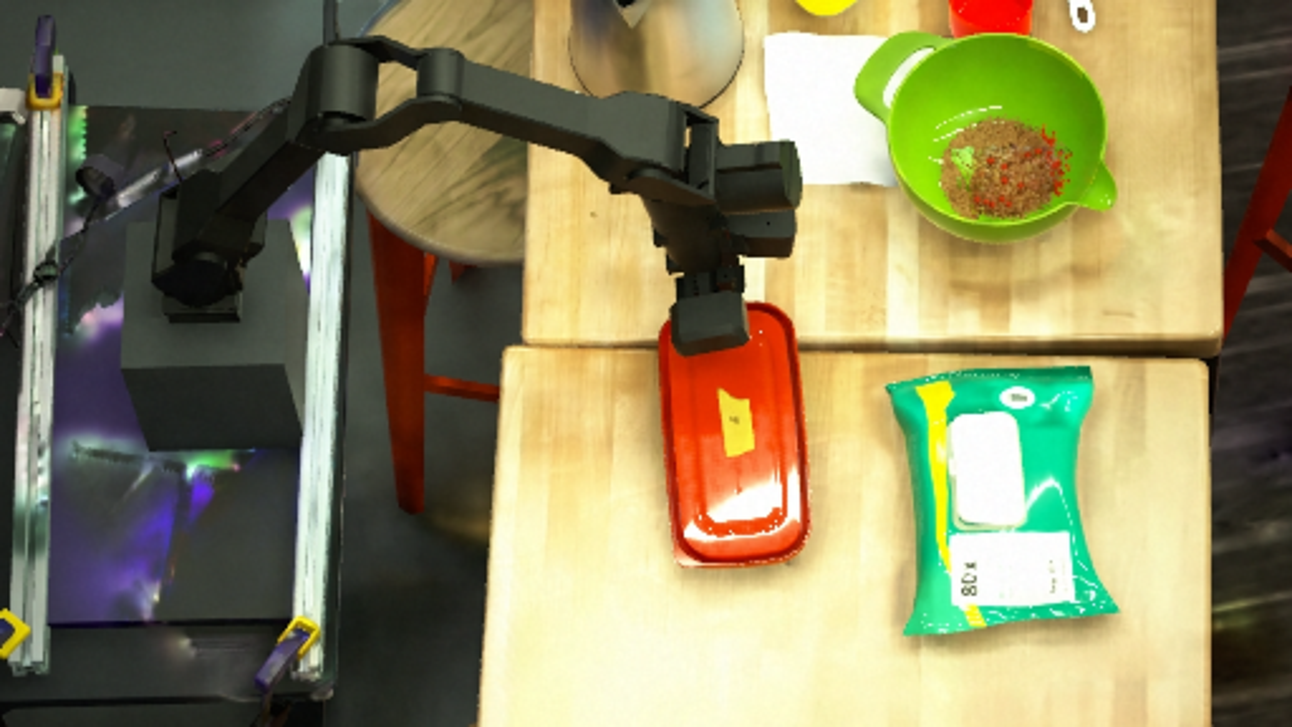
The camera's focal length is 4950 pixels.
depth from camera for the red tray
(Unit: feet) Round it. Digits only. -> 14
Is the breadth of the green bowl at <1053, 99> smaller than 1 foot? -> Yes.
Camera distance of the green bowl at <1053, 99> (feet)? Round it. Digits only. -> 14
